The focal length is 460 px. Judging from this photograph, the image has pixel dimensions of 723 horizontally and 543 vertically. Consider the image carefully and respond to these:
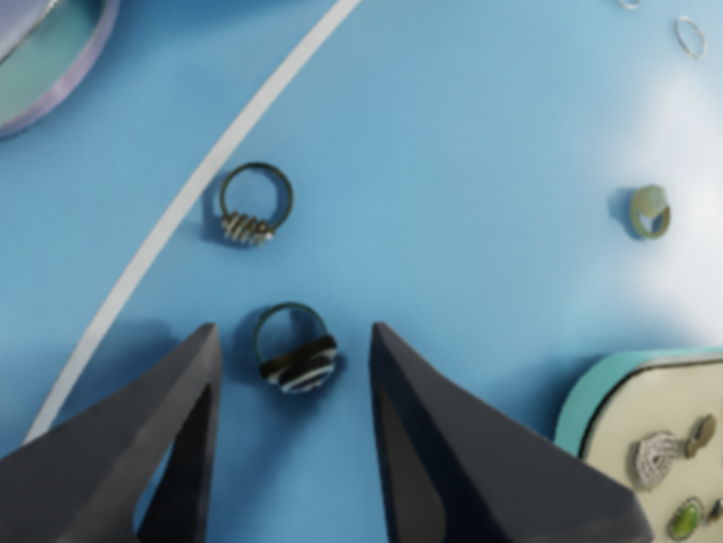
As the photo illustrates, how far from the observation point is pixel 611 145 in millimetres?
135

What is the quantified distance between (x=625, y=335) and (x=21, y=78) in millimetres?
183

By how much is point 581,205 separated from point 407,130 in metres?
0.06

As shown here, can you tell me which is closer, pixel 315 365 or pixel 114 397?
pixel 114 397

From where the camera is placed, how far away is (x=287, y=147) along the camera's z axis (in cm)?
12.2

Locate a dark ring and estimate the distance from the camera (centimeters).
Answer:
[306,359], 10.9 centimeters

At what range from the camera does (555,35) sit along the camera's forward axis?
0.13 metres

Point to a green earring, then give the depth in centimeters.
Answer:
(685, 513), 10.7 centimeters

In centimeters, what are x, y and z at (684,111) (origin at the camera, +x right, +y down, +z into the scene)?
(12.6, -6.0, 14.1)

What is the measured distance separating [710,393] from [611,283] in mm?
49

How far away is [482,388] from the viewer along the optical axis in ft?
0.42

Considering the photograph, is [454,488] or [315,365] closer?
[454,488]

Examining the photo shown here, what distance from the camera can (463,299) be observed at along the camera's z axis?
0.13m

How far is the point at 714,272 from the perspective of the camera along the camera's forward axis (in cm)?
14.0

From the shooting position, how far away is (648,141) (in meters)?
0.14

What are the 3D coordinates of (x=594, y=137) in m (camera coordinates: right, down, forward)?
(0.077, -0.043, 0.135)

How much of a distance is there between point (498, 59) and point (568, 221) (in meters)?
0.06

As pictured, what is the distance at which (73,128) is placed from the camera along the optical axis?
0.326 ft

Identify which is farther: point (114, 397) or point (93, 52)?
point (93, 52)
